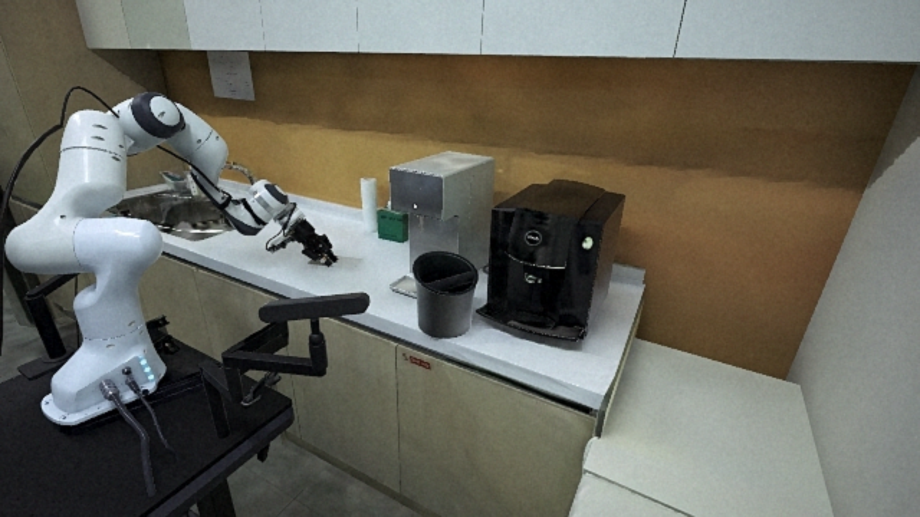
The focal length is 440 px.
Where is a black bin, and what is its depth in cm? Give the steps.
Pixel: (449, 275)
Edge pixels: (414, 273), (478, 273)
Size in the image = 478 − 414 = 64 px
Physical size ≈ 17.1 cm
Depth = focal length × physical size ÷ size in the image = 440 × 17.1 ÷ 64 = 117.6 cm
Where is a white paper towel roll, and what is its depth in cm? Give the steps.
Pixel: (368, 203)
Edge pixels: (368, 178), (371, 232)
Size in the image = √((371 − 368)² + (232 − 178)²) = 54 px
Physical size ≈ 22.3 cm
Depth = focal length × physical size ÷ size in the image = 440 × 22.3 ÷ 54 = 181.7 cm
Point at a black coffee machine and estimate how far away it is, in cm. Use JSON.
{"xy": [534, 287], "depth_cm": 116.6}
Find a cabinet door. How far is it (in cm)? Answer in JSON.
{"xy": [361, 398], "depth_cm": 141.5}
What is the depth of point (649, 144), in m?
1.304
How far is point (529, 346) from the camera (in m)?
1.110
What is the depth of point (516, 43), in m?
1.077
